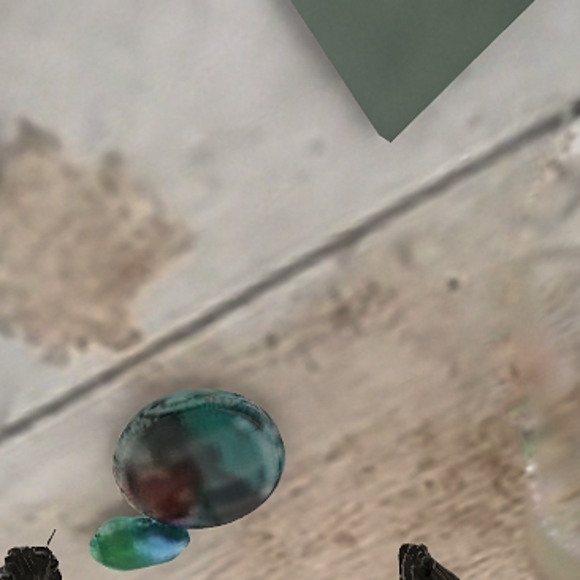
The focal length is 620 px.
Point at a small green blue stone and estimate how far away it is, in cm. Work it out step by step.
Pixel: (130, 539)
Edges: (89, 544), (188, 544)
Size in pixels = 188 - 89 = 99 px
Physical size ≈ 1.9 cm
Distance from the camera = focal length · physical size / size in pixels = 620 · 1.9 / 99 = 11.9 cm
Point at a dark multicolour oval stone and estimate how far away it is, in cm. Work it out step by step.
Pixel: (197, 446)
Edges: (112, 458), (285, 458)
Size in pixels = 285 - 112 = 173 px
Physical size ≈ 3.1 cm
Distance from the camera = focal length · physical size / size in pixels = 620 · 3.1 / 173 = 11.1 cm
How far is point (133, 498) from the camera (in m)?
0.111
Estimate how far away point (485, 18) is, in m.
0.084
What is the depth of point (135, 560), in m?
0.117
